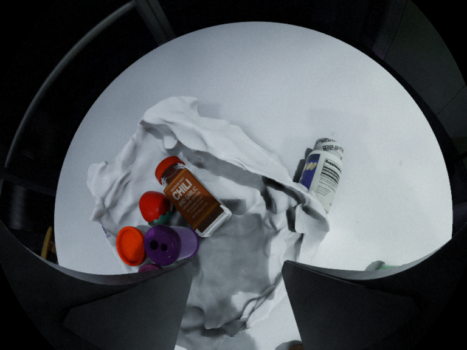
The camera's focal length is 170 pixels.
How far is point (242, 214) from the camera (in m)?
0.196
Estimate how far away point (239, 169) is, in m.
0.202
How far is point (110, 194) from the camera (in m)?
0.188
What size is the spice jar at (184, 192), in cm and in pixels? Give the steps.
Physical size ~ 9.7 cm
Edge pixels: (164, 171), (218, 227)
Apparent size = sqrt((218 - 164)**2 + (227 - 171)**2) = 78 px
